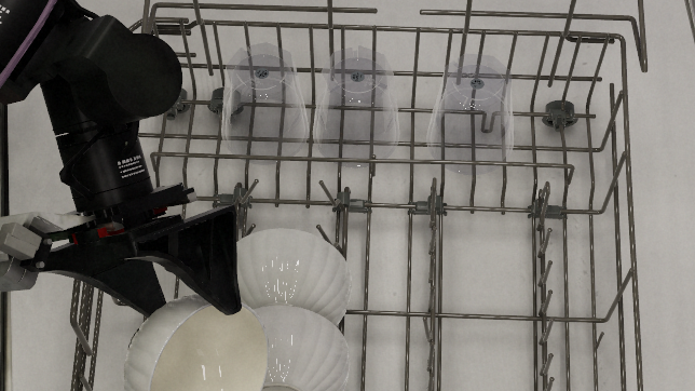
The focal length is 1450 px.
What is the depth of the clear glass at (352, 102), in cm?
134.3
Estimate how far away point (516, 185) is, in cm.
143.2
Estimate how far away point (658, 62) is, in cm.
149.5
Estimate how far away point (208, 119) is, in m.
1.450
